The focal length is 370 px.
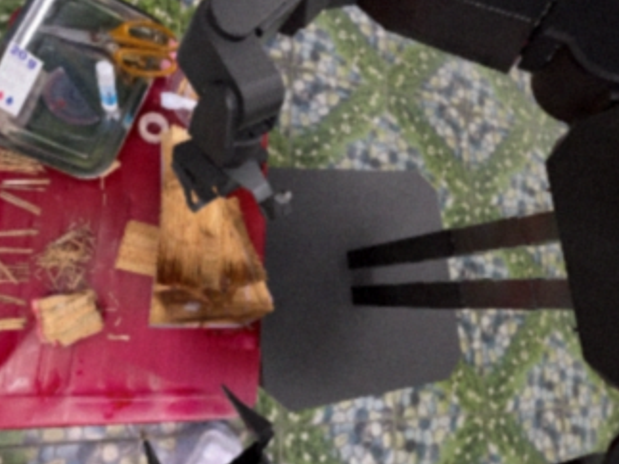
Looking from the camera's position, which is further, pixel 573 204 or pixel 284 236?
pixel 284 236

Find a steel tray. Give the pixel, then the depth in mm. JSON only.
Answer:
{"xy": [89, 150], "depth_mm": 535}

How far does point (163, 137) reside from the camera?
1.892 feet

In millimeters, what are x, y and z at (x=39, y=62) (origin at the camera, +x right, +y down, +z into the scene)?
(-407, -254, 502)

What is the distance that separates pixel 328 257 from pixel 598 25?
2.290ft

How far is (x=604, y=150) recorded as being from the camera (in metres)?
0.381

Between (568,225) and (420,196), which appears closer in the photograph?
(568,225)

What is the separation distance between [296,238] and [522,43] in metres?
0.634

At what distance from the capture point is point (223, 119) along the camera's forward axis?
338mm

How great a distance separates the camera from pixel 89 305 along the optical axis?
49.0cm

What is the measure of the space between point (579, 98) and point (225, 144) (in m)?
0.359

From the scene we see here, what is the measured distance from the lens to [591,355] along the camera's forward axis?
0.395 metres

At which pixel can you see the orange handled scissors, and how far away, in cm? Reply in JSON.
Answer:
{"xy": [83, 37], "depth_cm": 54.7}

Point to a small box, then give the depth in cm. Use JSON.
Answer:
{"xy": [14, 92], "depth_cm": 47.8}

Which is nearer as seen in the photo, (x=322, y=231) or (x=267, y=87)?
(x=267, y=87)

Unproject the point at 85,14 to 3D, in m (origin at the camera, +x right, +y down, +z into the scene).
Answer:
(-0.375, -0.360, 0.566)

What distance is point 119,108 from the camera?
0.567m

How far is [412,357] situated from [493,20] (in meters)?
0.853

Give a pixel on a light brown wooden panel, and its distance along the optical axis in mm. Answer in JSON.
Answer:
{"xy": [137, 236], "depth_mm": 547}

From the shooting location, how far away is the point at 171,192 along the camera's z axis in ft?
1.878

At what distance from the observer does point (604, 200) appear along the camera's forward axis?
1.252 feet
